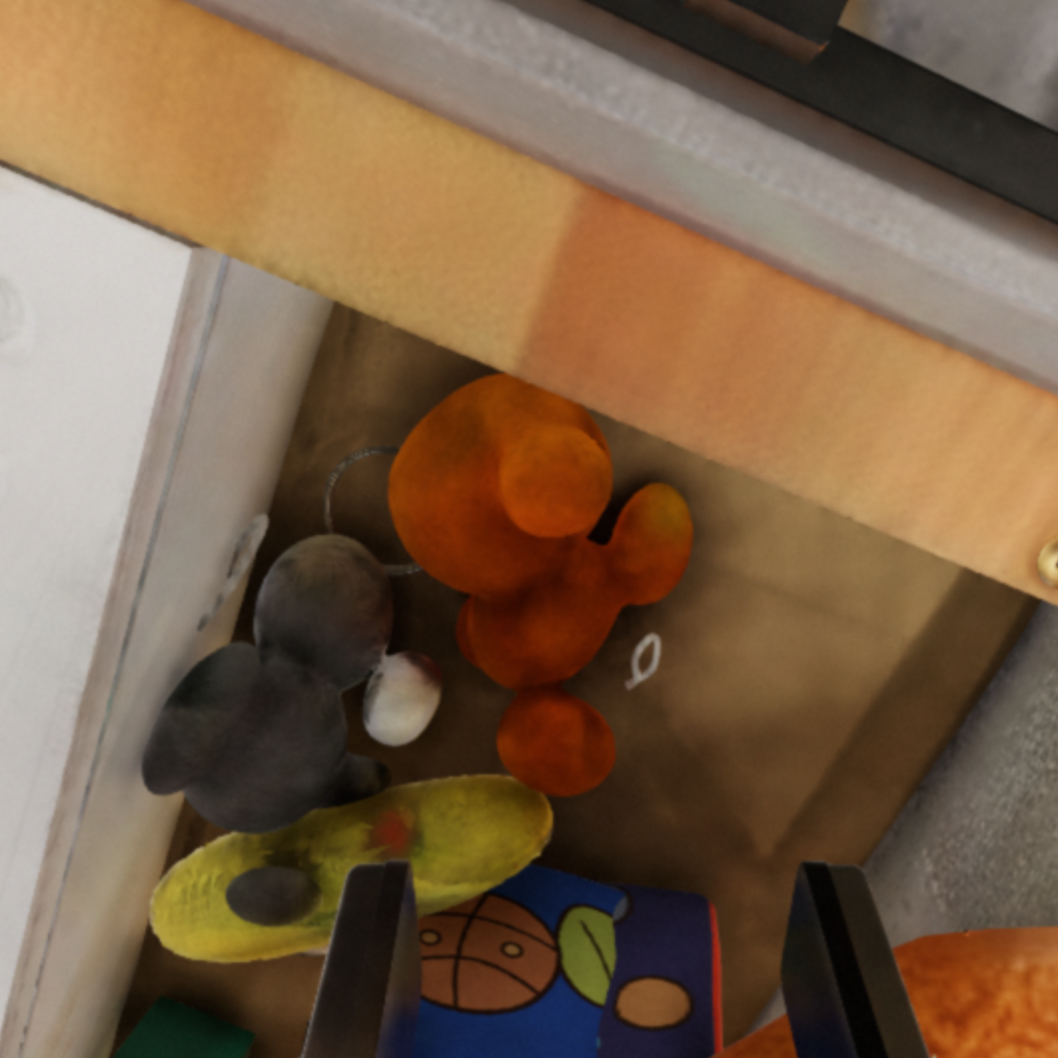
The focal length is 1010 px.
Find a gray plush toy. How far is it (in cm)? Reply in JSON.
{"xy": [254, 769], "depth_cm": 18.4}
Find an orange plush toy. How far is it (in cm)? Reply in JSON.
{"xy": [528, 573], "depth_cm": 18.1}
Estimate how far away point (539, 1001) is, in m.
0.198
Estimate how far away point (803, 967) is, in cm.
11.6
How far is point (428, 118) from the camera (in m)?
0.102
